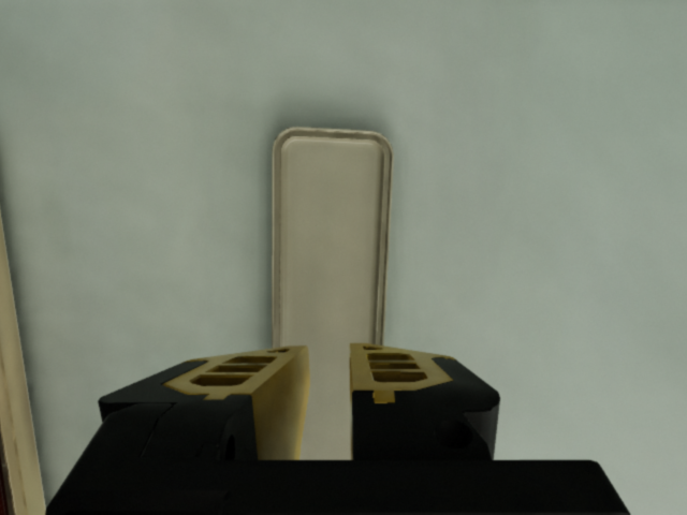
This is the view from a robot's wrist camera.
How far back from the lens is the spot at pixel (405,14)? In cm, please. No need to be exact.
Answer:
21 cm.
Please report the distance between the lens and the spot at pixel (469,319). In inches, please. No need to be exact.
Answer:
Close to 10 in.
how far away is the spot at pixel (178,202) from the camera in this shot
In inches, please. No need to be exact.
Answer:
I'd say 9 in.
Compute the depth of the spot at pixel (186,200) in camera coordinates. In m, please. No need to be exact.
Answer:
It's roughly 0.23 m from the lens.
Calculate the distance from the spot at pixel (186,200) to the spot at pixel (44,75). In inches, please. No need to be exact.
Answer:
The distance is about 3 in.
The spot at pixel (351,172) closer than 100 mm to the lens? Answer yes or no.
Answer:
no
